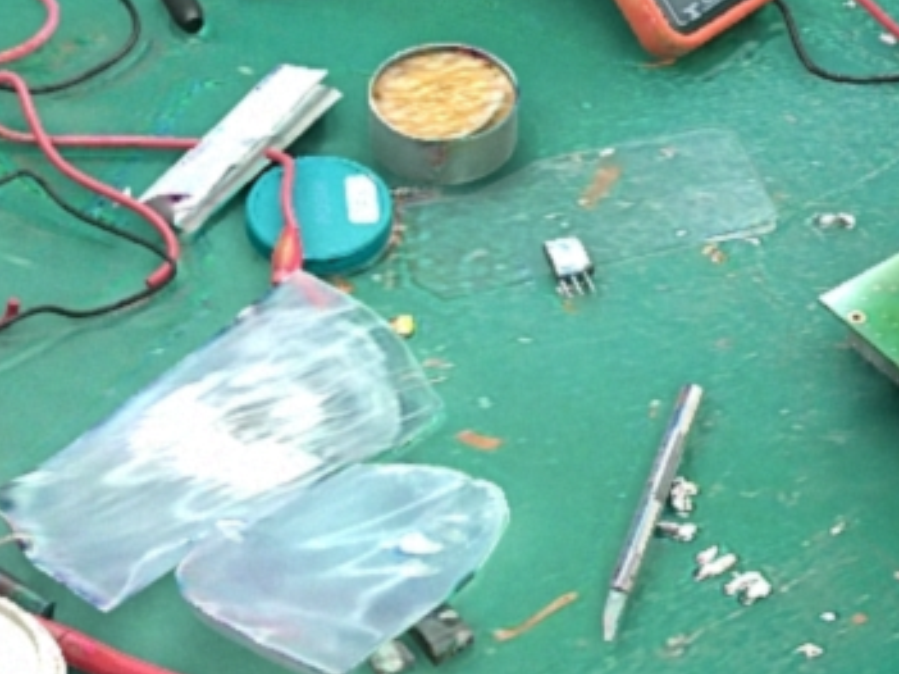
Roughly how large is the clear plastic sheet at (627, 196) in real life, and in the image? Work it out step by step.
True span ≈ 15.9 cm
Edges: (407, 248), (752, 168)
Apparent span = √((752 − 407)² + (248 − 168)²) = 354 px
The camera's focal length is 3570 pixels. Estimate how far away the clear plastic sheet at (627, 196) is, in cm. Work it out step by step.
Distance = focal length × true span ÷ apparent span = 3570 × 15.9 ÷ 354 = 160.3 cm
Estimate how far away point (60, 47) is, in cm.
161.7
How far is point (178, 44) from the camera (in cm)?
161.6
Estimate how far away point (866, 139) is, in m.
1.570
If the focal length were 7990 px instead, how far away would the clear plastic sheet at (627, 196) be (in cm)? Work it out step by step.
Distance = focal length × true span ÷ apparent span = 7990 × 15.9 ÷ 354 = 358.9 cm
